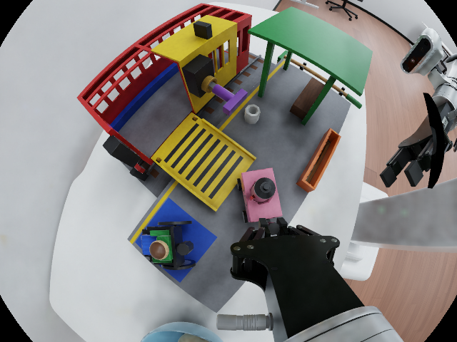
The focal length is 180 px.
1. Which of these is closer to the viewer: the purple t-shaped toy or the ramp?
The purple t-shaped toy
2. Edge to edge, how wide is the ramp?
12.4 cm
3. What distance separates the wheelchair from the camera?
17.3 cm
